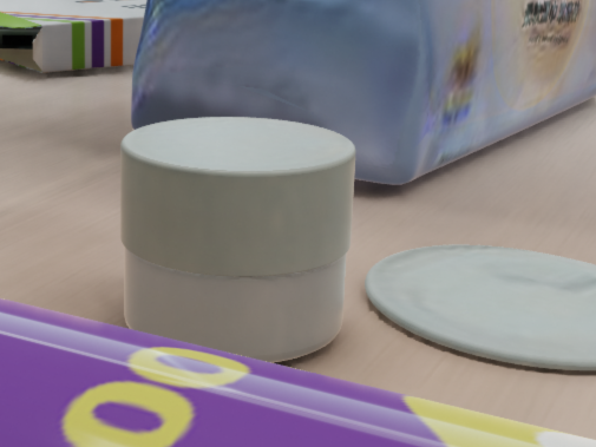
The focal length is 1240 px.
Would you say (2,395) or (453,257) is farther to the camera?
(453,257)

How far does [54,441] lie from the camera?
4.24 inches

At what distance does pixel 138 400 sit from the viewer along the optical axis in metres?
0.112

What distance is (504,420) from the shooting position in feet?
0.378

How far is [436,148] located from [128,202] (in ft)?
0.555

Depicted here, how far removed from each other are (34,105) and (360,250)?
0.219 m

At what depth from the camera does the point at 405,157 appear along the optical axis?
0.400 meters

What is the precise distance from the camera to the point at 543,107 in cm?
49.9

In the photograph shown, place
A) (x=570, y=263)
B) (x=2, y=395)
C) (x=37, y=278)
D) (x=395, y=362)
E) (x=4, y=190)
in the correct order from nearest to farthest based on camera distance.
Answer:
(x=2, y=395) → (x=395, y=362) → (x=37, y=278) → (x=570, y=263) → (x=4, y=190)

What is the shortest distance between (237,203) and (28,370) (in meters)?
0.143

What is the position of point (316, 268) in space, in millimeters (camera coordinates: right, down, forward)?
(4, 10, 272)

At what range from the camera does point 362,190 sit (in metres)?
0.413

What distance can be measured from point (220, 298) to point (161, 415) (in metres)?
0.156

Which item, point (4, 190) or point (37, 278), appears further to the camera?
point (4, 190)

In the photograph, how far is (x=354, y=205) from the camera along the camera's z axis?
1.299 feet

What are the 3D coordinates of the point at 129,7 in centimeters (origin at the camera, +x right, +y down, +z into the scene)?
(-8.7, -11.2, 63.5)

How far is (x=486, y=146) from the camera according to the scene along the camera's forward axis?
0.479 m
